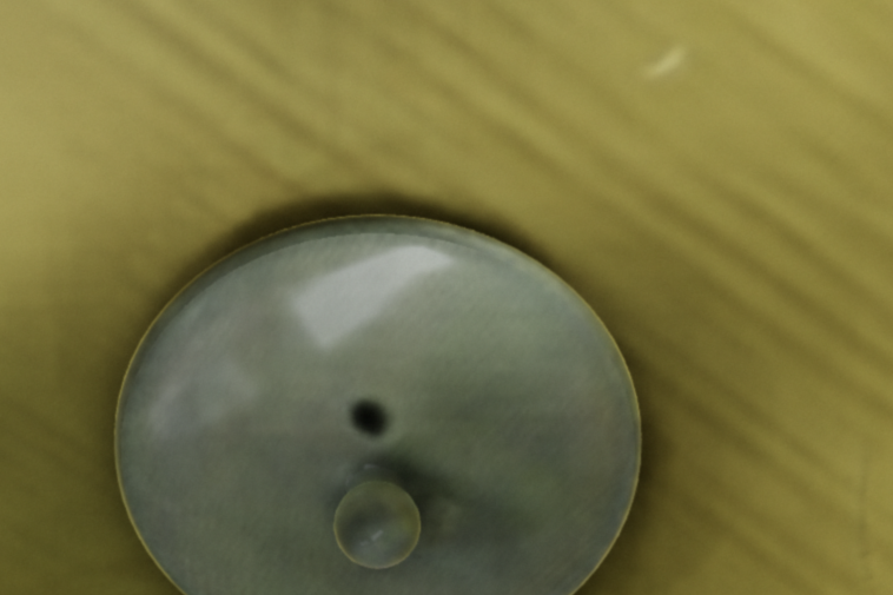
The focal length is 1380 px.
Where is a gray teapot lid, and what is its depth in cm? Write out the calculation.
Position in the image: (468, 356)
Endpoints: (118, 407), (638, 407)
Apparent span = 638 - 118 = 520 px
Physical span ≈ 5.3 cm
Distance from the camera = focal length · physical span / apparent span = 1380 · 5.3 / 520 = 14.1 cm
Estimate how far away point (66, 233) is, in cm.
14.8
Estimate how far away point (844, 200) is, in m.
0.14
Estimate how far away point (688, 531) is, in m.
0.16
